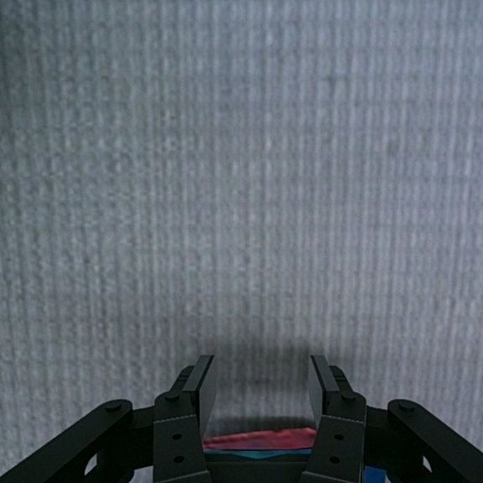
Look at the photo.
| TCP to the surface at [267, 311] along tool axis | 16 millimetres. |
| pre-approach fingertip alignment for the surface at [323, 102] | Right: 29 millimetres, up: 129 millimetres. |
| gripper-frame vertical shift to the surface at [267, 311] | Up: 28 millimetres. |
| the surface at [323, 102] offset from fingertips along pointing direction | 9 millimetres. |
